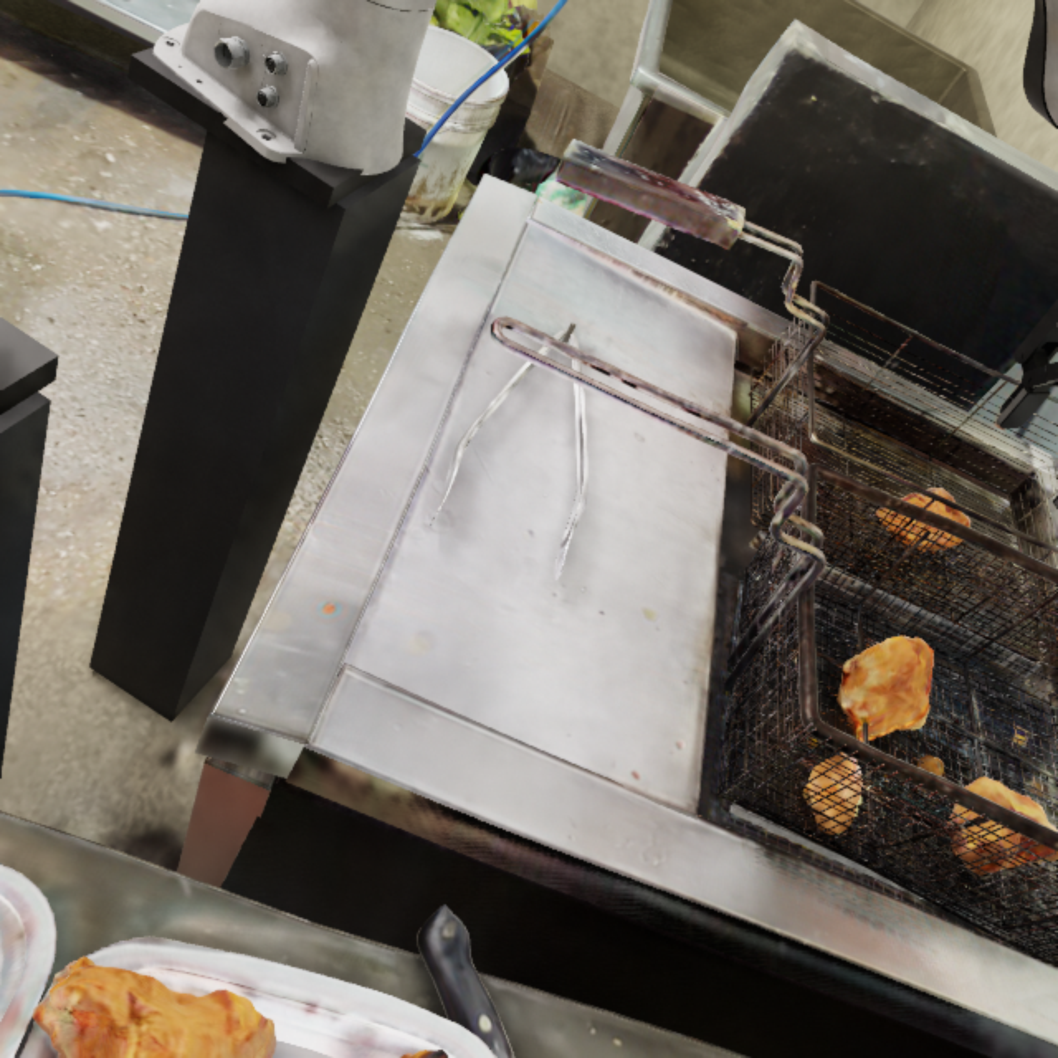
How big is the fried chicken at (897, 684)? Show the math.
Physical size ≈ 7.1 cm
Edges: (836, 699), (931, 676)
Size in pixels = √((931 − 836)² + (699 − 676)²) = 98 px
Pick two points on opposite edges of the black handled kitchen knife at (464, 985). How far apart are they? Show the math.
Physical size ≈ 2.1 cm
Edges: (439, 995), (480, 980)
Size in pixels = √((480 − 439)² + (995 − 980)²) = 44 px
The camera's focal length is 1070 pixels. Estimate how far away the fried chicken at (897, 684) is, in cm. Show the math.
Distance = focal length × physical size / size in pixels = 1070 × 7.1 / 98 = 77.5 cm
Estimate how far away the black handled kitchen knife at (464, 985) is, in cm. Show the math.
Distance = focal length × physical size / size in pixels = 1070 × 2.1 / 44 = 51.1 cm
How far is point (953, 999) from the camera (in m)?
0.628
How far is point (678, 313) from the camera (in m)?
1.035
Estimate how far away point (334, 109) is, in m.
0.871
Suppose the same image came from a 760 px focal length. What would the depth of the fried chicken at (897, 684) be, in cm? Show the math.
Distance = focal length × physical size / size in pixels = 760 × 7.1 / 98 = 55.1 cm
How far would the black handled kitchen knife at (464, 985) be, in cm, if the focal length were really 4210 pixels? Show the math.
Distance = focal length × physical size / size in pixels = 4210 × 2.1 / 44 = 200.9 cm
